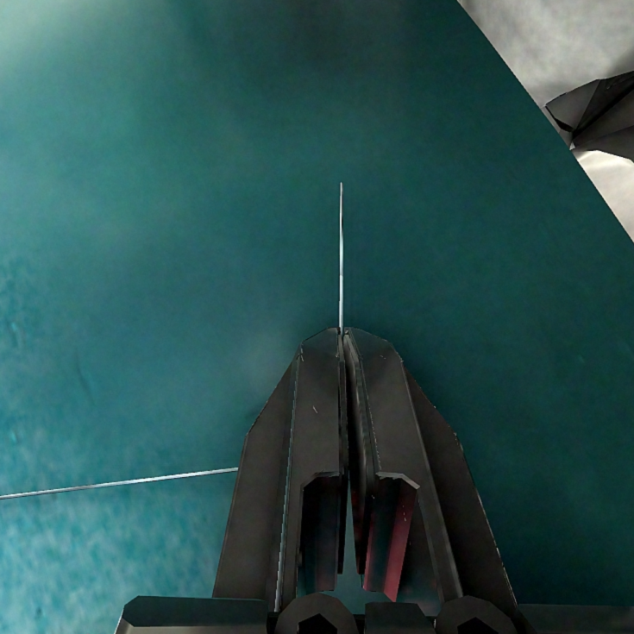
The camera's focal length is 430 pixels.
Operator: The thin silver solder wire at (228, 469) — depth?
[A] 6.5 cm
[B] 4.2 cm
[C] 10.2 cm
Robot: [C]
Operator: Depth of the spot at (614, 470) from the viewer?
[A] 20.9 cm
[B] 5.2 cm
[C] 10.4 cm
[D] 42.1 cm
Robot: [C]
Operator: Find out if the spot at (91, 56) is farther than 9 cm from the camera
[A] Yes
[B] No
Robot: [A]
Operator: what depth is the spot at (416, 612) at
[A] 7.4 cm
[B] 1.7 cm
[C] 4.5 cm
[D] 2.7 cm
Robot: [D]
Operator: the camera and the spot at (188, 354) more than 18 cm apart?
[A] Yes
[B] No
Robot: [B]
